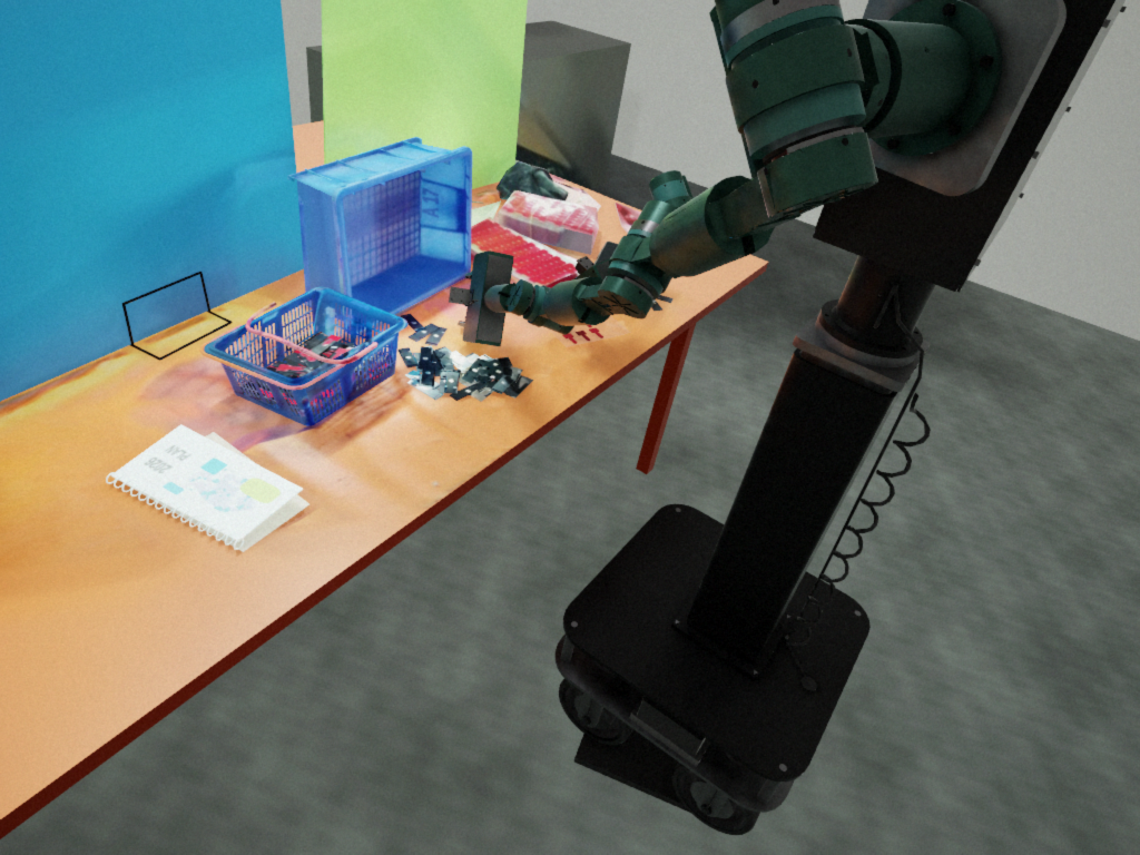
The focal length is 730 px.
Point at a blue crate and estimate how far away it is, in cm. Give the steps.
Location: (410, 193)
Opposite edges: (377, 149), (402, 310)
Size in the image = √((402 - 377)² + (310 - 149)²) = 163 px
True size ≈ 29.2 cm
Depth = focal length · true size / size in the image = 730 · 29.2 / 163 = 130.8 cm
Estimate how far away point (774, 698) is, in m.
1.259
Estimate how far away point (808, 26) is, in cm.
46.2
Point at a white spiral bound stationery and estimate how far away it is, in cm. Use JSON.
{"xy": [209, 475], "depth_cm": 94.7}
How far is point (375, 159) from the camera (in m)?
1.295
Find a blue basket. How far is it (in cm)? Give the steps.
Location: (231, 365)
Opposite edges: (239, 396), (380, 309)
Size in the image = √((380 - 239)² + (396 - 309)²) = 166 px
True size ≈ 25.4 cm
Depth = focal length · true size / size in the image = 730 · 25.4 / 166 = 111.7 cm
